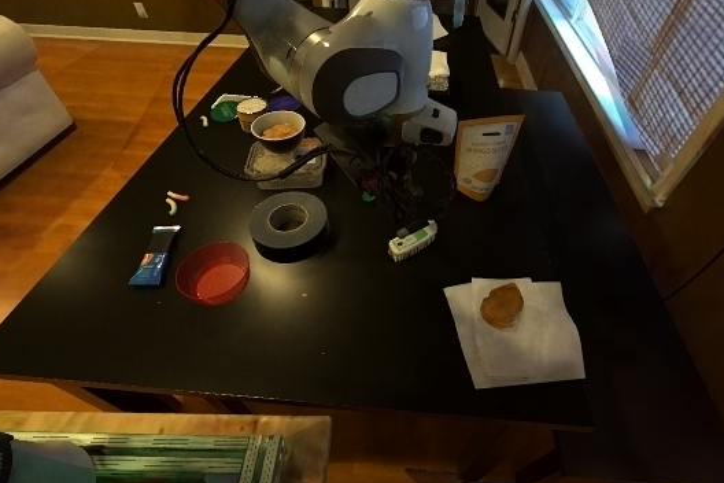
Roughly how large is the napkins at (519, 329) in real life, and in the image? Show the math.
Actual span ≈ 20.2 cm
Endpoints: (458, 335), (574, 324)
Apparent span = √((574 − 458)² + (335 − 324)²) = 117 px
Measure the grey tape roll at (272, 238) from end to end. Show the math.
Actual span ≈ 15.3 cm
Endpoints: (248, 227), (328, 227)
Apparent span = 328 − 248 = 80 px
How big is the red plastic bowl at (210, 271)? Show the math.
Actual span ≈ 12.8 cm
Endpoints: (177, 273), (249, 273)
Apparent span = 249 − 177 = 72 px
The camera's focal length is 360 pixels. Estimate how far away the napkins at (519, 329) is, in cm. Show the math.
Depth = focal length × actual span ÷ apparent span = 360 × 20.2 ÷ 117 = 62.2 cm
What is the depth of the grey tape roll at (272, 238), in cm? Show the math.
Depth = focal length × actual span ÷ apparent span = 360 × 15.3 ÷ 80 = 68.8 cm
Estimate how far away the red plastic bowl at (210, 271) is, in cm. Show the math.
Depth = focal length × actual span ÷ apparent span = 360 × 12.8 ÷ 72 = 64.0 cm
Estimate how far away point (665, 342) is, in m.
0.921
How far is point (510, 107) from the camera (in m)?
1.718
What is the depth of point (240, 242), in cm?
73.2
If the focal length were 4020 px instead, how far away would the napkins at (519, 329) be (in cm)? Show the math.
Depth = focal length × actual span ÷ apparent span = 4020 × 20.2 ÷ 117 = 694.1 cm
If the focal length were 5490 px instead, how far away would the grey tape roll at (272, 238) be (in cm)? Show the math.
Depth = focal length × actual span ÷ apparent span = 5490 × 15.3 ÷ 80 = 1050.0 cm
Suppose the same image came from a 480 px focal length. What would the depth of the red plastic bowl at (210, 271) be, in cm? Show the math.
Depth = focal length × actual span ÷ apparent span = 480 × 12.8 ÷ 72 = 85.3 cm
